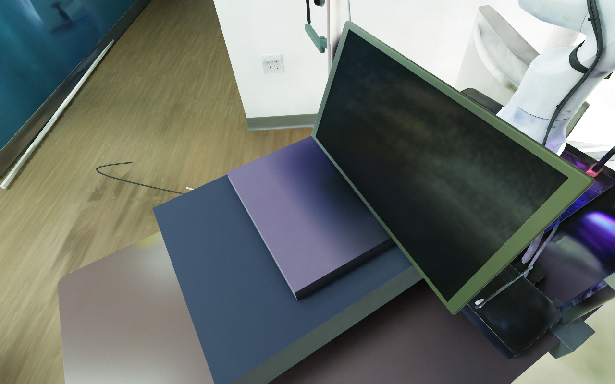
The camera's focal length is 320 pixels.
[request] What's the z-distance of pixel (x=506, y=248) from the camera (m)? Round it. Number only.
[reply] 0.36
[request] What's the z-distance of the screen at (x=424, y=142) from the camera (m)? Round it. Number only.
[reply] 0.43
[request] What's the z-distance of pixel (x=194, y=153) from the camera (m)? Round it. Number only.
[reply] 2.04
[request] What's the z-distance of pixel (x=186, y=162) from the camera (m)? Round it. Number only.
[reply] 1.99
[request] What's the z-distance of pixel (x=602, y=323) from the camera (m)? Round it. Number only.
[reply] 1.23
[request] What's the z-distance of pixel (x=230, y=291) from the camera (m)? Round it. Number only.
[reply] 0.51
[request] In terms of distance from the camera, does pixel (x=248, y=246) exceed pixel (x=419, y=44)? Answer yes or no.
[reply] No
